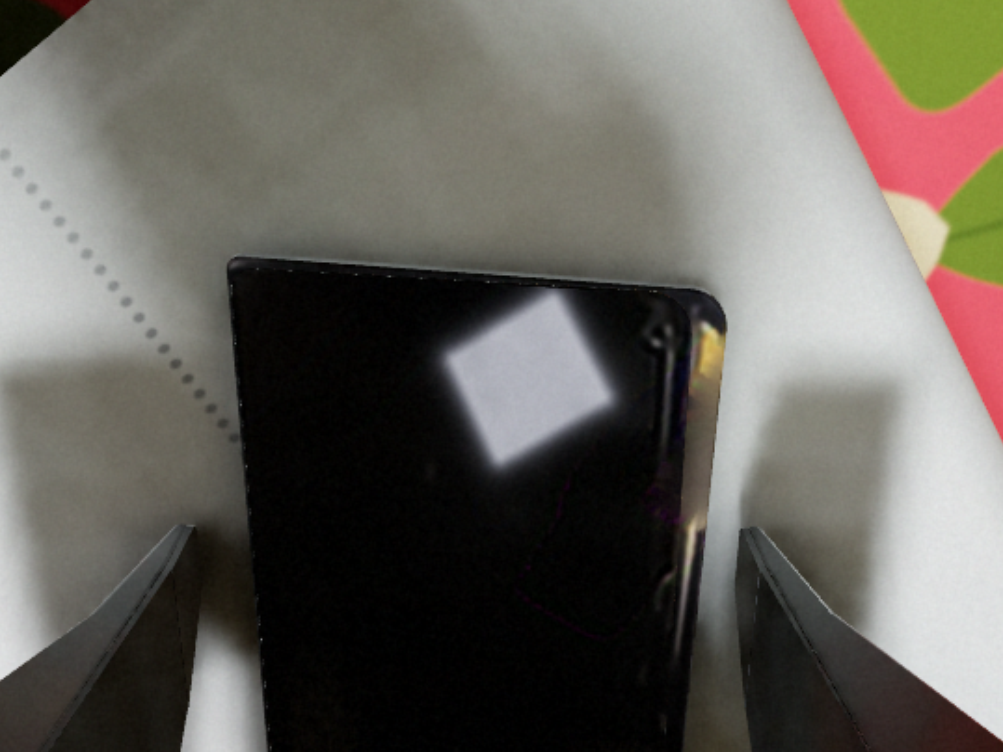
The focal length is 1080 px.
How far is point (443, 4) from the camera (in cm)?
14.2
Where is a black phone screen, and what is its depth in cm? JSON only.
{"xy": [533, 624], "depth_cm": 17.4}
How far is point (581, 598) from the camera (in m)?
0.172
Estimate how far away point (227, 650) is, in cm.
18.2
